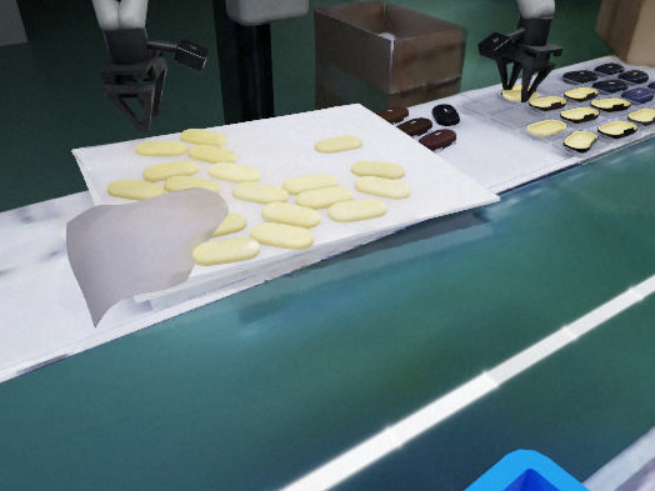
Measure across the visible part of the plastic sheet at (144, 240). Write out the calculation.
True size: about 20.7 cm
Edge pixels: (75, 277), (223, 199)
Size in pixels = sqrt((223 - 75)^2 + (277 - 199)^2) = 167 px
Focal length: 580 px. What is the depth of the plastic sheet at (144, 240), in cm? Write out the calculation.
Depth = focal length * true size / size in pixels = 580 * 20.7 / 167 = 71.9 cm
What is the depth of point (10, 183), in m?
2.499
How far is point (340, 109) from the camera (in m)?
1.078
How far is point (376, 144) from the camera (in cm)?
95.4
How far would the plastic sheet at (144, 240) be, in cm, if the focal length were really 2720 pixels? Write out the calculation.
Depth = focal length * true size / size in pixels = 2720 * 20.7 / 167 = 337.1 cm
